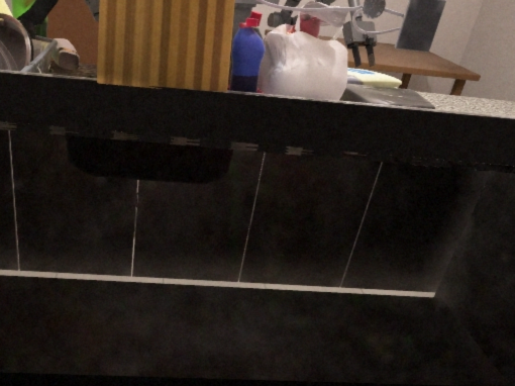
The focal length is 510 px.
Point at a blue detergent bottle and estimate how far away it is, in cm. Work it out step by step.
Pixel: (244, 53)
Edges: (244, 91), (251, 18)
Size in the image = √((251 - 244)² + (91 - 18)²) = 73 px
Actual size ≈ 15.1 cm
Depth = focal length · actual size / size in the image = 510 · 15.1 / 73 = 105.5 cm
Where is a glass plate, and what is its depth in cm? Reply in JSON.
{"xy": [8, 60], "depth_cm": 106.9}
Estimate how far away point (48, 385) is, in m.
1.551
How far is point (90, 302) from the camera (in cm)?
182.5
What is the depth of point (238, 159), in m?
1.772
